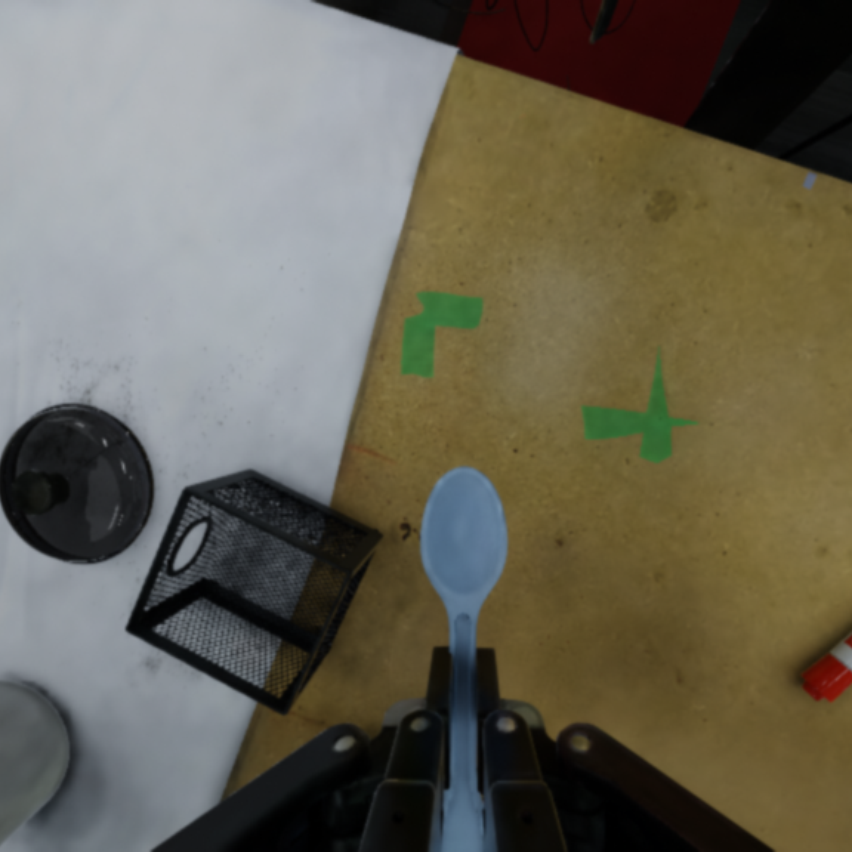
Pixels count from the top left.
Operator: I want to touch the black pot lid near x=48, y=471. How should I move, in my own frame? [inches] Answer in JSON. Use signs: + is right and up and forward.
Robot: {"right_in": -11.9, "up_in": 2.6, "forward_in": 5.1}
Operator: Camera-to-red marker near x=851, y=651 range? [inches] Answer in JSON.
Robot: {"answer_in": 9.5}
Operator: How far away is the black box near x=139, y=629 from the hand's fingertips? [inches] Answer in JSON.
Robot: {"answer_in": 8.6}
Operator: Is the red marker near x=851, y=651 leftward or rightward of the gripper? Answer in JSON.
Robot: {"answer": "right"}
